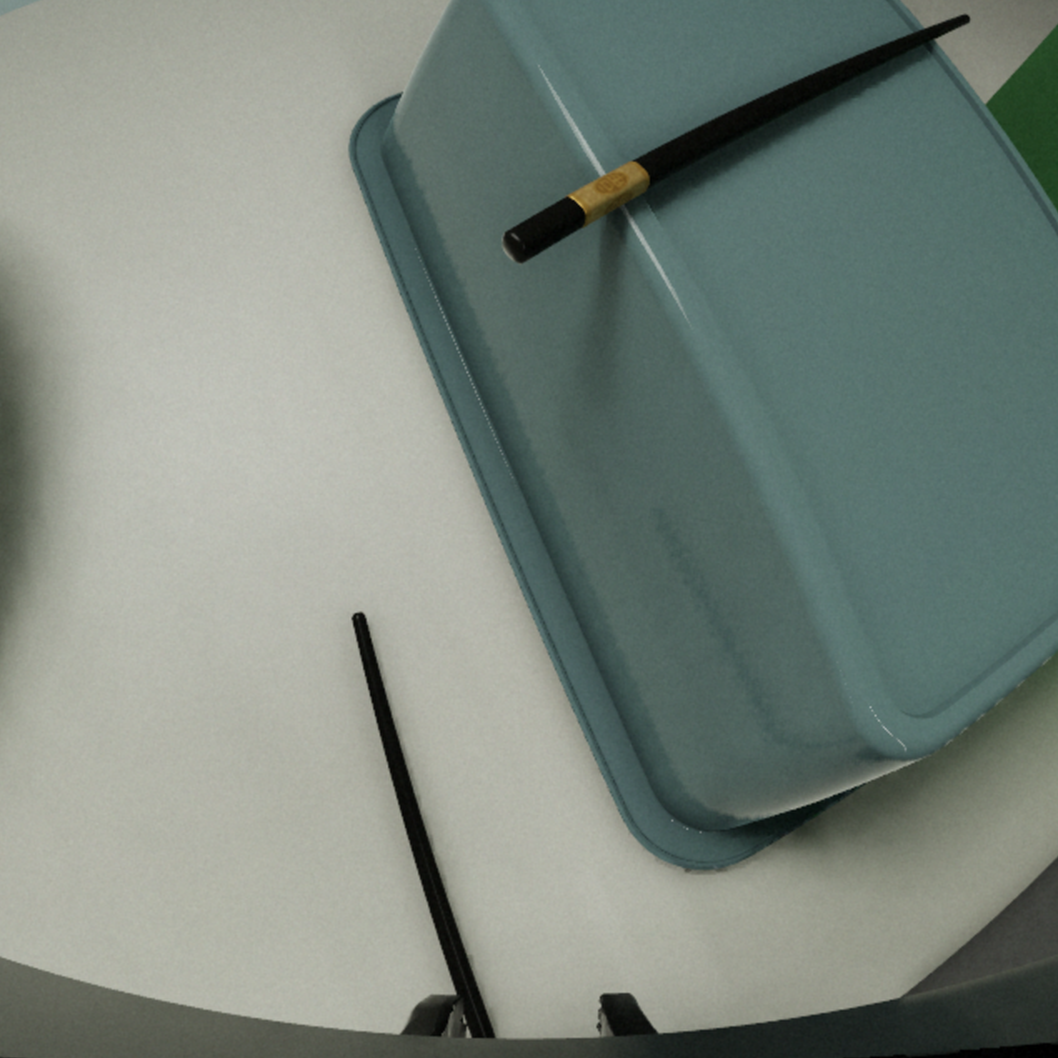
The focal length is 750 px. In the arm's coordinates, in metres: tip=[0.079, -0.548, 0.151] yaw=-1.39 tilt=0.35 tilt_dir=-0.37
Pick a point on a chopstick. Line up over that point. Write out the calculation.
Chopstick: pixel (445, 927)
Going straight down, the gripper lands at: (478, 914)
Gap right in the picture ≈ -0.010 m
Gap up in the picture ≈ -0.002 m
Picture right, in the arm's axes = (cos(yaw), sin(yaw)) = (cos(-1.39), sin(-1.39)) = (0.180, -0.984)
Picture up, in the arm's axes = (-sin(yaw), cos(yaw)) = (0.984, 0.180)
Move = gap right * picture right + gap up * picture up = -0.010 * (0.180, -0.984) + (-0.002) * (0.984, 0.180) = (-0.004, 0.009) m
Goal = tip + move = (0.079, -0.548) + (-0.004, 0.009) = (0.075, -0.539) m
Distance to move = sqrt((-0.004)^2 + 0.009^2) = 0.010 m
Already lined up (within 0.02 m)? 0.010 < 0.02, so yes
